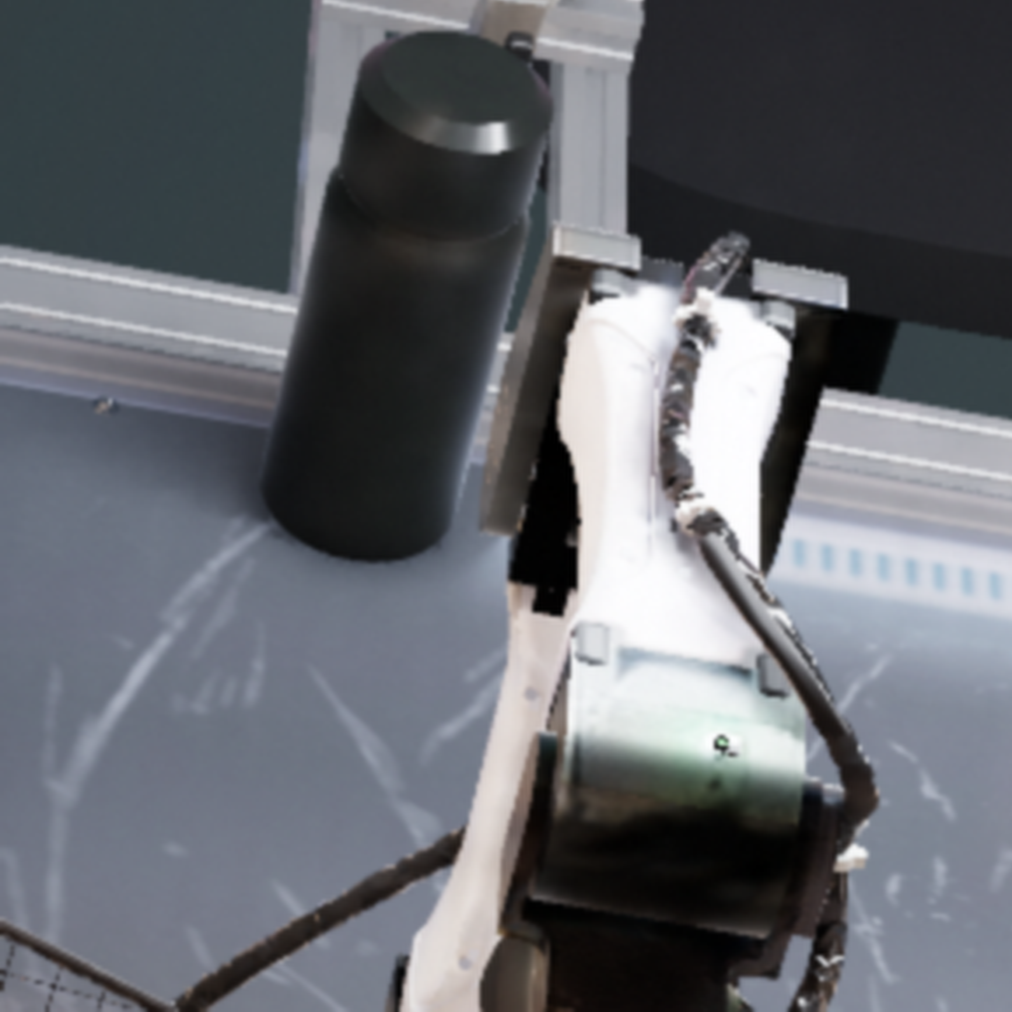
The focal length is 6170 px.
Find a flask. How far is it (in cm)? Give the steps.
Location: (390, 467)
Edges: (304, 270), (507, 321)
Span in pixels = √((507 − 304)² + (321 − 270)²) = 209 px
Real span ≈ 8.1 cm
Depth = focal length × real span / span in pixels = 6170 × 8.1 / 209 = 239.1 cm
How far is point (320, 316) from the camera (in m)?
2.384
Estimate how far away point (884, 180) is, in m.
3.240
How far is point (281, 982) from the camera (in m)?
2.245
